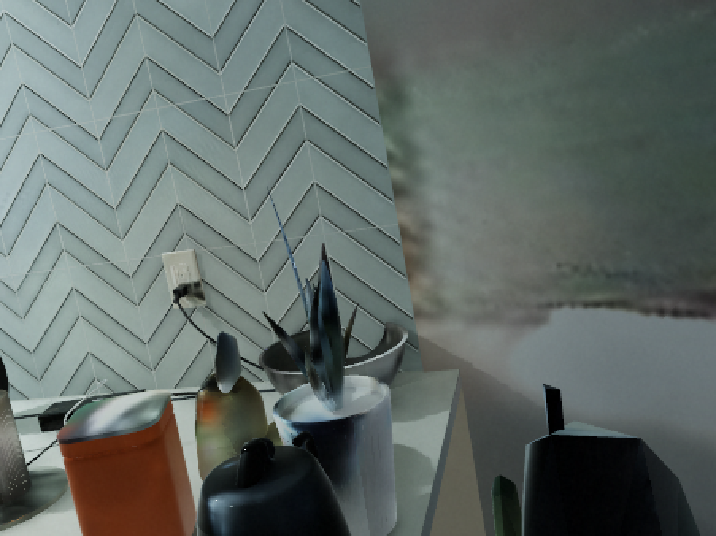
### Checking: how far is the potted plant @ (350, 409) from the orange canister @ (100, 465)? (in inches)
12.3 inches

### depth of the potted plant @ (350, 409)
(in inches)
35.2 inches

### Can you see whether the point at (240, 411) or the point at (130, 427) is farther from the camera?
The point at (240, 411)

### From the camera, how far is the orange canister @ (100, 465)? (in inches)
34.9 inches

### what is distance of the point at (359, 400) to the camera
(in inches)
36.2 inches

### How far from the camera would you say the point at (267, 482) is? (in inches)
26.1 inches

### The point at (219, 360) is how far from the camera? (in inches)
38.8 inches

### Say the depth of the point at (11, 416). (in inches)
45.1 inches

